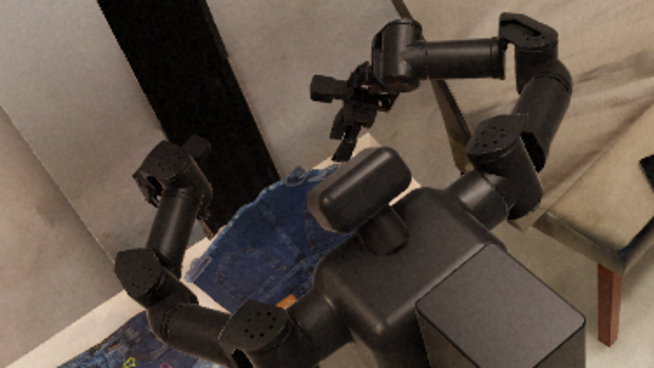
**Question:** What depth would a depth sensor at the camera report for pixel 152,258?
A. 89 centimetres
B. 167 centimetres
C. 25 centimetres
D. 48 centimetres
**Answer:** B

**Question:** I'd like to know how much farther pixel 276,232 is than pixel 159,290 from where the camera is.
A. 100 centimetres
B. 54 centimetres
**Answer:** B

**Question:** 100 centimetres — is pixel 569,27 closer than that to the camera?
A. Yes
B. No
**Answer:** B

